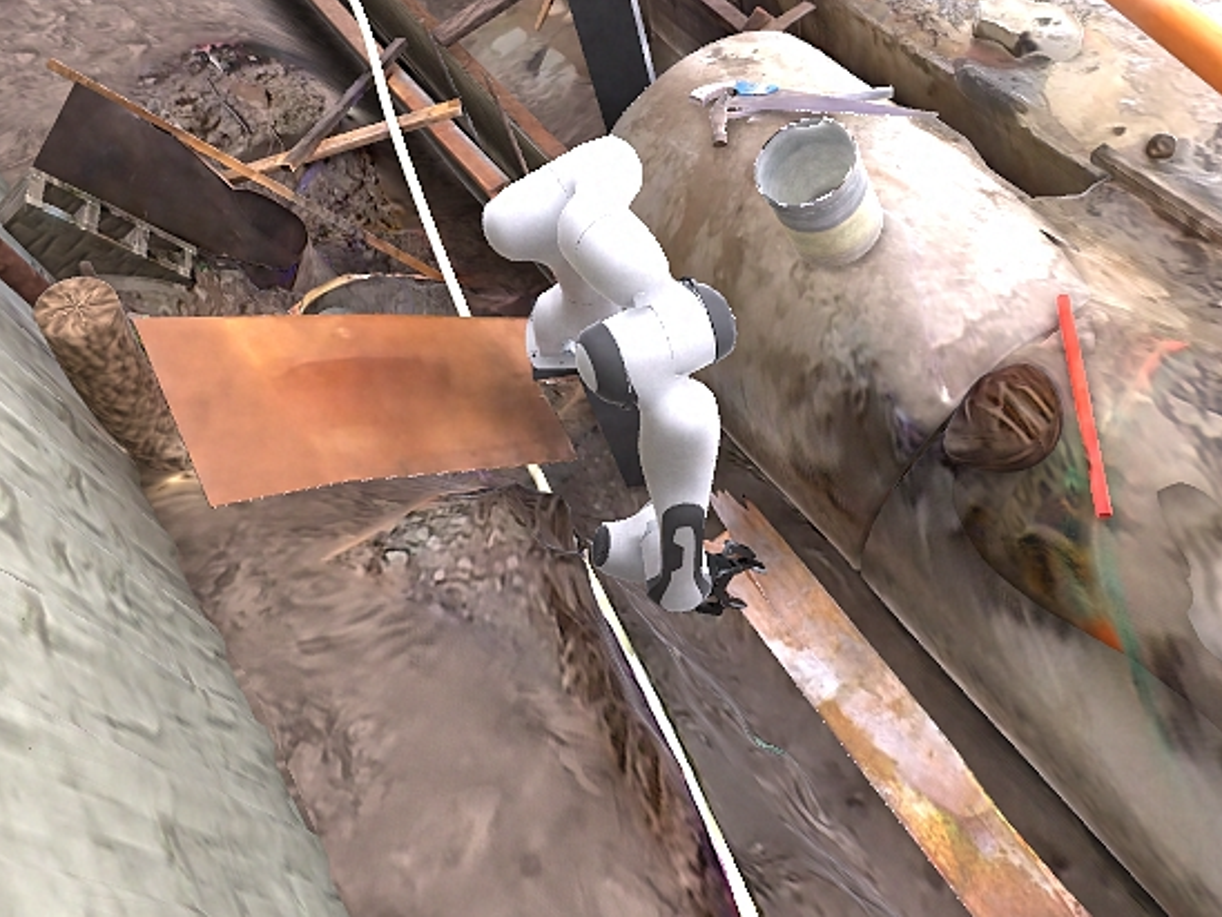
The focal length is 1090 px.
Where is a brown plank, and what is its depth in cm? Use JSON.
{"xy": [302, 427], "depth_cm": 164.0}
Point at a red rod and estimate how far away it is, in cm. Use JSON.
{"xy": [1093, 447], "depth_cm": 161.5}
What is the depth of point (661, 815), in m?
1.529
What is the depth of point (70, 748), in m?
0.945
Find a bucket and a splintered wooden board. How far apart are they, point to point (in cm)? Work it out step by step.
Bucket: pixel (808, 190), depth ≈ 200.6 cm
Splintered wooden board: pixel (846, 659), depth ≈ 191.4 cm
Gap in the image plane ≈ 84.4 cm
Depth gap = 200.6 - 191.4 = 9.2 cm
Total distance = √(gap in the image plane² + depth gap²) = √(84.4² + 9.2²) = 84.9 cm
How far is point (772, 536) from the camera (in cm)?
209.6
